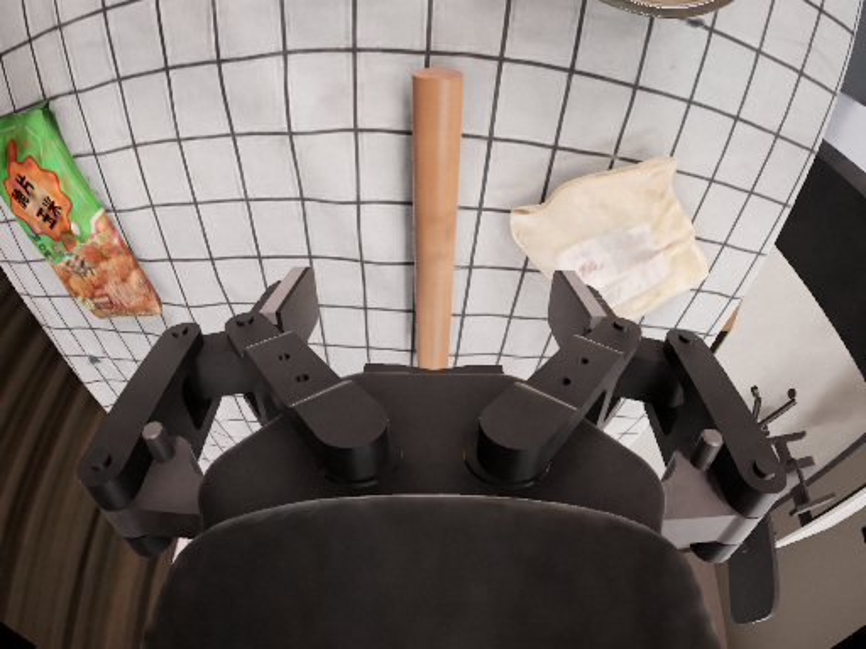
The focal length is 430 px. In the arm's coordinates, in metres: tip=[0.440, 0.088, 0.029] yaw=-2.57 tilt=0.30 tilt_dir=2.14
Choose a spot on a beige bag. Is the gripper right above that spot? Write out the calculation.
Beige bag: pixel (574, 230)
Where the gripper would land: (435, 178)
Gap right in the picture ~ 0.082 m
Gap up in the picture ~ -0.029 m
Picture right, in the arm's axes = (cos(yaw), sin(yaw)) = (cos(-2.57), sin(-2.57)) = (-0.841, -0.541)
Picture up, in the arm's axes = (-sin(yaw), cos(yaw)) = (0.541, -0.841)
Move = gap right * picture right + gap up * picture up = 0.082 * (-0.841, -0.541) + (-0.029) * (0.541, -0.841) = (-0.085, -0.020) m
New position = tip + move = (0.440, 0.088) + (-0.085, -0.020) = (0.355, 0.068) m
Length of the move = sqrt((-0.085)**2 + (-0.020)**2) = 0.087 m
Lined up (within 0.02 m)? 0.087 >= 0.02, so no
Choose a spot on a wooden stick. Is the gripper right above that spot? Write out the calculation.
Wooden stick: pixel (435, 257)
Where the gripper would land: (435, 178)
Gap right in the picture ~ 0.001 m
Gap up in the picture ~ -0.053 m
Picture right, in the arm's axes = (cos(yaw), sin(yaw)) = (cos(-2.57), sin(-2.57)) = (-0.841, -0.541)
Picture up, in the arm's axes = (-sin(yaw), cos(yaw)) = (0.541, -0.841)
Move = gap right * picture right + gap up * picture up = 0.001 * (-0.841, -0.541) + (-0.053) * (0.541, -0.841) = (-0.030, 0.044) m
New position = tip + move = (0.440, 0.088) + (-0.030, 0.044) = (0.410, 0.132) m
Length of the move = sqrt((-0.030)**2 + 0.044**2) = 0.053 m
Lined up (within 0.02 m)? 0.053 >= 0.02, so no
